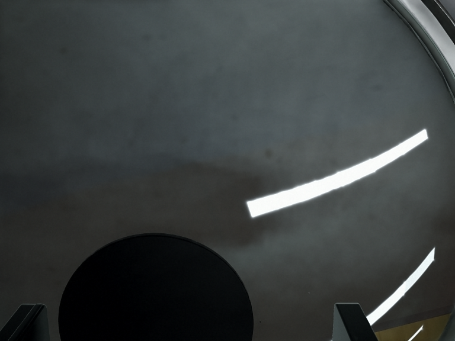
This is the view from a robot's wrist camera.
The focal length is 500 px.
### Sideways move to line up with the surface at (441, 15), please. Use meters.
0.088 meters right

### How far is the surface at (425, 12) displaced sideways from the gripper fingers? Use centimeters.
8.3 centimeters right

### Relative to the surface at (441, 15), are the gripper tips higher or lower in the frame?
lower

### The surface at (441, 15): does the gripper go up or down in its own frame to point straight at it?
up

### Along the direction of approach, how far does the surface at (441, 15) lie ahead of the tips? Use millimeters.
40 millimeters

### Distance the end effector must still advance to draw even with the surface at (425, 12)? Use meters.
0.042 meters

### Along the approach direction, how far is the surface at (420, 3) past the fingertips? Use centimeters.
4.2 centimeters

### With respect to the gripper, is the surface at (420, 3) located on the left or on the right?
right

